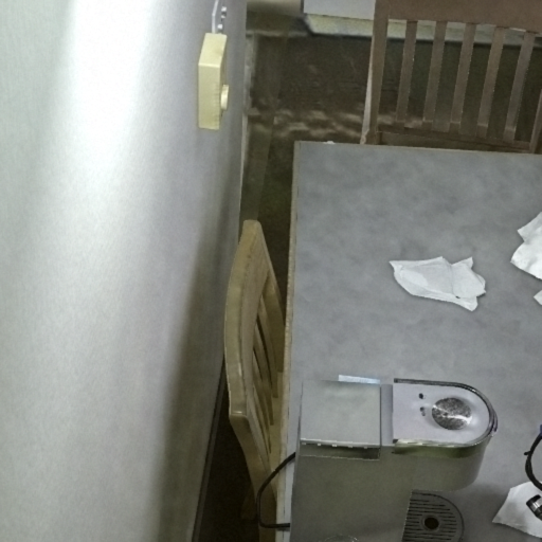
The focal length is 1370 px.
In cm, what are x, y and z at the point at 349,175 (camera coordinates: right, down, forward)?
(15.2, -18.4, 263.8)

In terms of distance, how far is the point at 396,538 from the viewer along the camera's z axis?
2015mm

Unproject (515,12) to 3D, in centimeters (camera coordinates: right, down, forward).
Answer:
(51.3, -54.5, 288.7)

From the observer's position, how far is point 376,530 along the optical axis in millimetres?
2004

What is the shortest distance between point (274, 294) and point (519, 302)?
43.4 centimetres

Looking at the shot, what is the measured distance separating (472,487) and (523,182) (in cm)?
72.4

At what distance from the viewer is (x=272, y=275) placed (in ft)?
7.951

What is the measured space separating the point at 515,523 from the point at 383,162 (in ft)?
2.726

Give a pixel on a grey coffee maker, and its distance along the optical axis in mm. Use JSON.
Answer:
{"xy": [403, 446], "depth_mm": 1843}

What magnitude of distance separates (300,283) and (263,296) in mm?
71

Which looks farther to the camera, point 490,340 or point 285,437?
point 490,340

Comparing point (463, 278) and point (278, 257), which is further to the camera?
point (278, 257)

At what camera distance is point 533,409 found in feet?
7.449

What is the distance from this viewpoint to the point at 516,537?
2.101 meters

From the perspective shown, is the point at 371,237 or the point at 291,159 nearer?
the point at 371,237

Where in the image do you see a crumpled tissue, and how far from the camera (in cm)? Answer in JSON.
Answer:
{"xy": [459, 283], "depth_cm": 244.5}

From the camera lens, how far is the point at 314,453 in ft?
6.140

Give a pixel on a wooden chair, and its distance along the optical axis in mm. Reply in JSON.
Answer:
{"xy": [530, 14], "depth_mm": 2882}

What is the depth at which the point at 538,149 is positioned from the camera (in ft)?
10.009

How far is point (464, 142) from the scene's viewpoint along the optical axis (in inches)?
121.02
